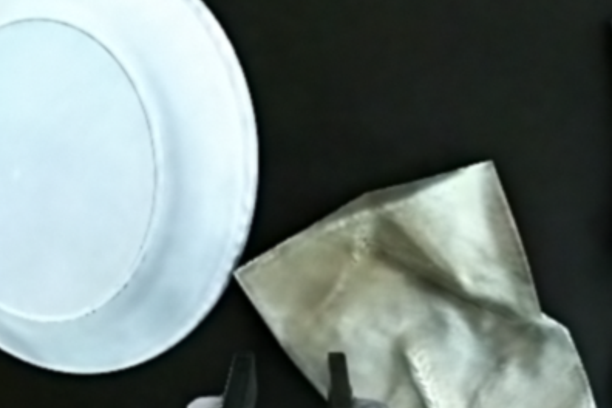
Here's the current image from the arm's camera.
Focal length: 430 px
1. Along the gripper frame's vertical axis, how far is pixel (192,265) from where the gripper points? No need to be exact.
4 cm up
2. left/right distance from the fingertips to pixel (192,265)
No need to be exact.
4 cm left
